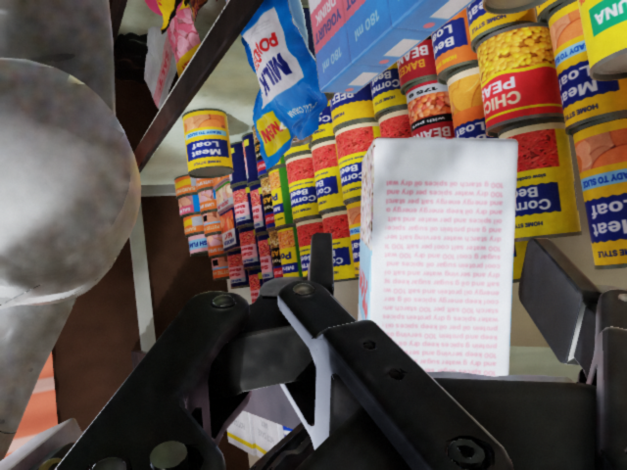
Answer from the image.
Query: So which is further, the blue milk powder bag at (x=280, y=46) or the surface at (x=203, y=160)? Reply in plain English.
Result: Of the blue milk powder bag at (x=280, y=46) and the surface at (x=203, y=160), the camera is farther from the surface at (x=203, y=160).
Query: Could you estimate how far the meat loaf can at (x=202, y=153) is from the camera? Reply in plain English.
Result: The photo places the meat loaf can at (x=202, y=153) at a depth of 0.735 m.
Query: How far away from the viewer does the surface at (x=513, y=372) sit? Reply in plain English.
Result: Measured from the camera, the surface at (x=513, y=372) is 0.385 m away.
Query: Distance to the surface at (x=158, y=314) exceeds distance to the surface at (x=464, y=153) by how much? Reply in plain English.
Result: The additional distance from the camera to the surface at (x=158, y=314), beyond the surface at (x=464, y=153), is 0.997 m.
